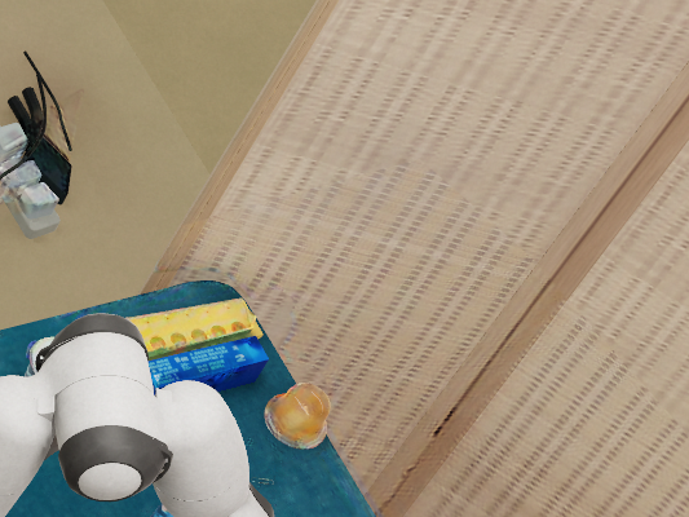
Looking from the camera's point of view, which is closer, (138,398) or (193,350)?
(138,398)

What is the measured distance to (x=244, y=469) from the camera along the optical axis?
370.8cm

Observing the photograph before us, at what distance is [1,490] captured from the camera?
3.631 metres

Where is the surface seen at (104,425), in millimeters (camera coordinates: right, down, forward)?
(-255, 177, 3543)

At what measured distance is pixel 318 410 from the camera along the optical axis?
4.517m

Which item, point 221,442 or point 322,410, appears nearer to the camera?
point 221,442

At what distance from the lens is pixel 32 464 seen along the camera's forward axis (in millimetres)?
3619

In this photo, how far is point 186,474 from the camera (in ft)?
11.974

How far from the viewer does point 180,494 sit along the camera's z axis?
3.678m

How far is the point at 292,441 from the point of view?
4.536 meters

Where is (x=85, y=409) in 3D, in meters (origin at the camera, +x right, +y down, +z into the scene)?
(-0.275, 0.160, 3.560)

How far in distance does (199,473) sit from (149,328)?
920 mm

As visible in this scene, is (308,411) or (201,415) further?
(308,411)

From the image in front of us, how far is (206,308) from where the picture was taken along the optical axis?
4.614 meters

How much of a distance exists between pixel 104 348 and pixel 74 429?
0.104 metres

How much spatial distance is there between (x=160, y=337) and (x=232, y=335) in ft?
0.338

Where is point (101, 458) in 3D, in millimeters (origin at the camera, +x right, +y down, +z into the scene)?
(-257, 211, 3532)

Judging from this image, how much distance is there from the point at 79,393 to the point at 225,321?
1047 mm

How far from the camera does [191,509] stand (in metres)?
3.698

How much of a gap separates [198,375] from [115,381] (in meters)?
0.899

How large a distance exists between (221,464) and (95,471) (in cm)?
17.5
